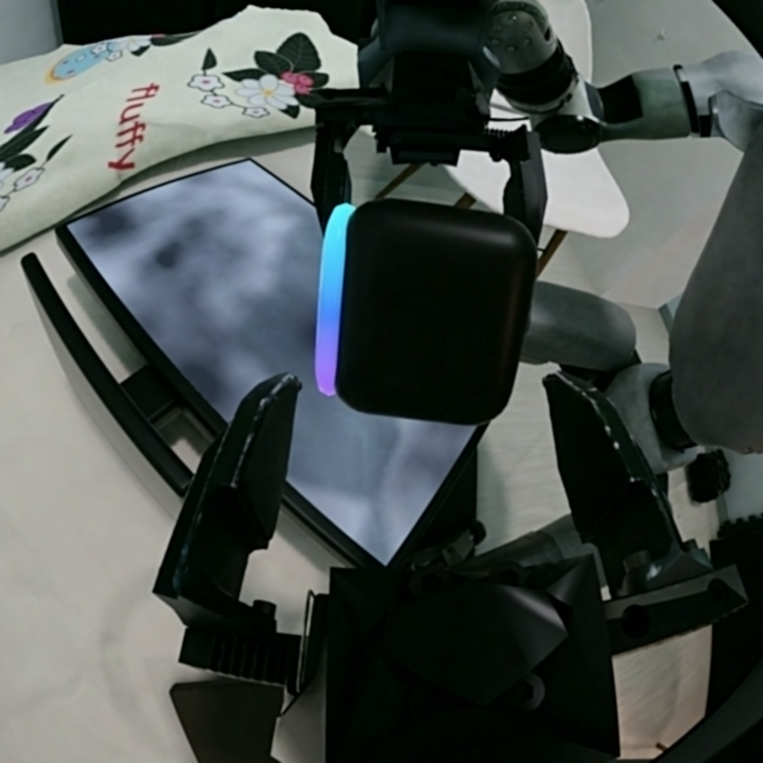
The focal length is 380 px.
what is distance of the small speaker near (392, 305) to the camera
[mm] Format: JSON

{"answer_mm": 119}

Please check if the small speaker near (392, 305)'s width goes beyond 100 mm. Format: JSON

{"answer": false}

